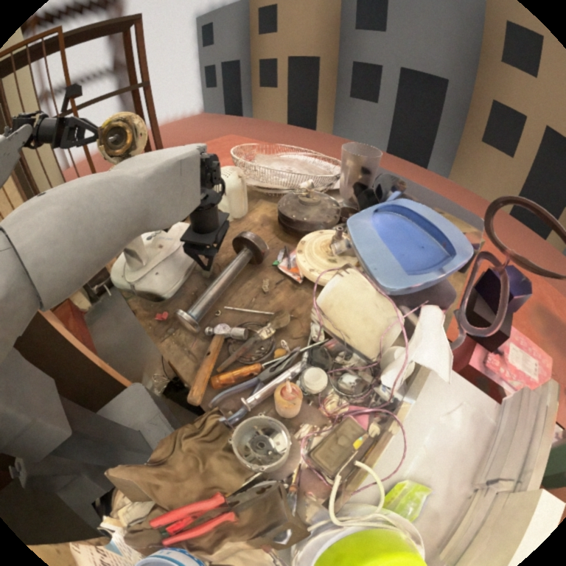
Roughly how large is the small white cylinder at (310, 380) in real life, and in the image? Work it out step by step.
True span ≈ 4.6 cm
Edges: (300, 384), (327, 375)
Span in pixels = √((327 − 300)² + (384 − 375)²) = 28 px
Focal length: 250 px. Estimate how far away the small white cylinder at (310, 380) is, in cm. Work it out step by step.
Distance = focal length × true span ÷ span in pixels = 250 × 4.6 ÷ 28 = 41.1 cm
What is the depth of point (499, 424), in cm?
35.5
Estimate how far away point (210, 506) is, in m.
0.233
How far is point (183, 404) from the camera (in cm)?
97.4
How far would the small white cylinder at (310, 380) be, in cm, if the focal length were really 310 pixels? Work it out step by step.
Distance = focal length × true span ÷ span in pixels = 310 × 4.6 ÷ 28 = 50.9 cm
